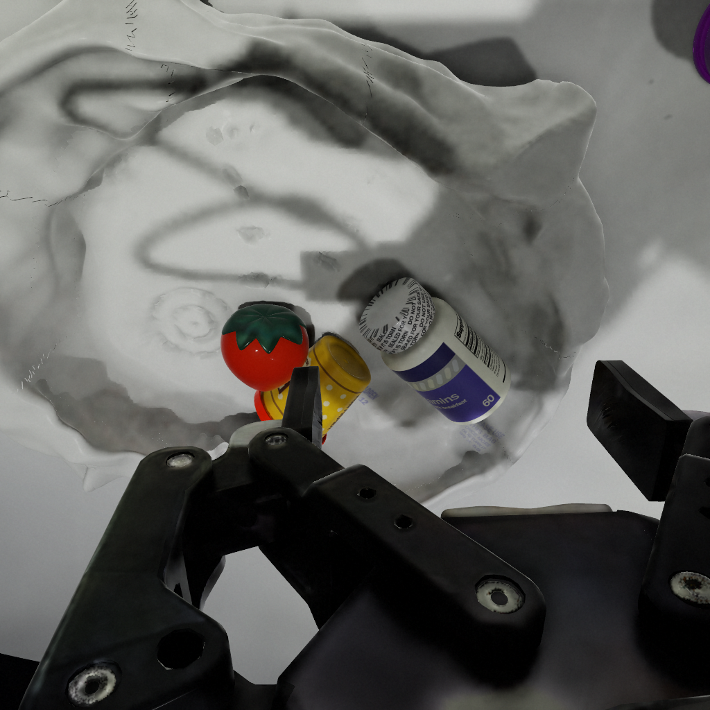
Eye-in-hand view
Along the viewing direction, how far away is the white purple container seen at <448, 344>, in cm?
28.7 centimeters.
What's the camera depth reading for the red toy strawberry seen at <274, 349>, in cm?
28.4 centimeters.
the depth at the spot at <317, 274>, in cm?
30.4 centimeters.
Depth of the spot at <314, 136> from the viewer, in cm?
26.1 centimeters.
